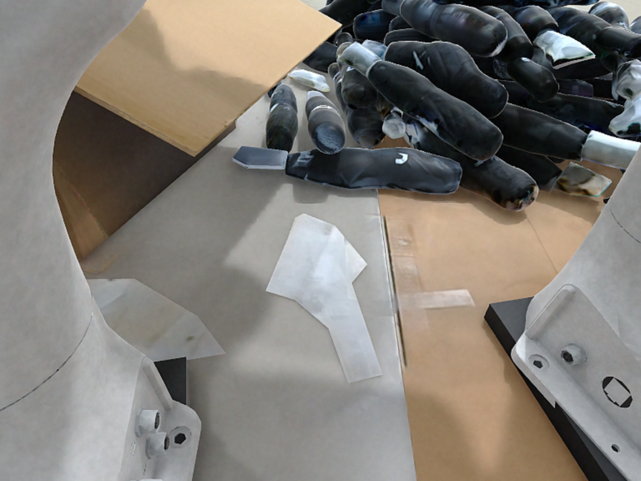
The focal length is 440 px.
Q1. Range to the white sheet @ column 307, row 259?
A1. 50.4 centimetres

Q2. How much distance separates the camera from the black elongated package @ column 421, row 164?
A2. 59.1 centimetres

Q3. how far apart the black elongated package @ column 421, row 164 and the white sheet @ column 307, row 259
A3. 21.4 centimetres

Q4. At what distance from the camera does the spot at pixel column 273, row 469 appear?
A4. 33.2 centimetres

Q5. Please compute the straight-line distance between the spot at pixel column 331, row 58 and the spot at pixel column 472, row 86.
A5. 42.7 centimetres

